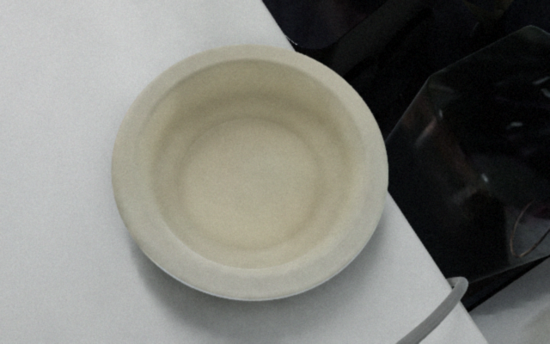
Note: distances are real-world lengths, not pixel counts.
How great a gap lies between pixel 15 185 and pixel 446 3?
111.9 centimetres

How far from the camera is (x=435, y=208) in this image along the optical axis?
839 millimetres

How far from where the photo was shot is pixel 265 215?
13.21 inches

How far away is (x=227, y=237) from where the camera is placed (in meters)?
0.329

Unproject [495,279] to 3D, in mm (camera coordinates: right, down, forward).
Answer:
(452, 219, 1094)

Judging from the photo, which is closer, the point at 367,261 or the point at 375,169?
the point at 375,169

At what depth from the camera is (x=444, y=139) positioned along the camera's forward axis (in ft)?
2.430

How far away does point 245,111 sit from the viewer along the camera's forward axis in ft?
1.169

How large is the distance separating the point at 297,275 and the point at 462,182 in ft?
1.694

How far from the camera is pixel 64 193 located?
331 millimetres

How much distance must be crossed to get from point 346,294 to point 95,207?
0.534 feet

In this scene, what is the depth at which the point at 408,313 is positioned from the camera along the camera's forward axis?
12.71 inches

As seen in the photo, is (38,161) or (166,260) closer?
(166,260)

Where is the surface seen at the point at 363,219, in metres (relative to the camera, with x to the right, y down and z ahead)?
(0.049, 0.027, 0.300)

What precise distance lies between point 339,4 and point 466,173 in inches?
12.35

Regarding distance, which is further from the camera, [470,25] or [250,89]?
[470,25]

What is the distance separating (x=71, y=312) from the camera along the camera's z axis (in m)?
0.307
